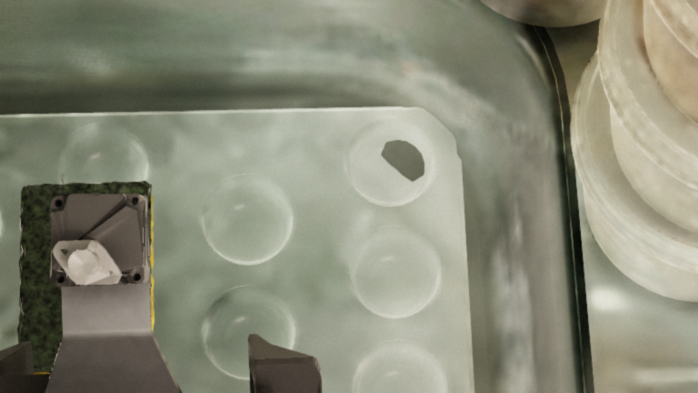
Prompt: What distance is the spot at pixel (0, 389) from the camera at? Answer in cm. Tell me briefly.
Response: About 59.8cm.

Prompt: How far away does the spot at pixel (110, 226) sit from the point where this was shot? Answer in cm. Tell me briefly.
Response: 54.5cm from the camera.

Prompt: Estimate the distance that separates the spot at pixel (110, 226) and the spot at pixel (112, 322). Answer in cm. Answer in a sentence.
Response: I get 3.4cm.

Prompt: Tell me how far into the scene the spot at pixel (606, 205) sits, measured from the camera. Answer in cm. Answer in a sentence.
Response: Its depth is about 75.1cm.

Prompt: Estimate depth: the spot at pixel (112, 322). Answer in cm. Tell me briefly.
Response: Maybe 56.4cm.

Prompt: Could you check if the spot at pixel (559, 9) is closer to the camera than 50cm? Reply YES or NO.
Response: NO.

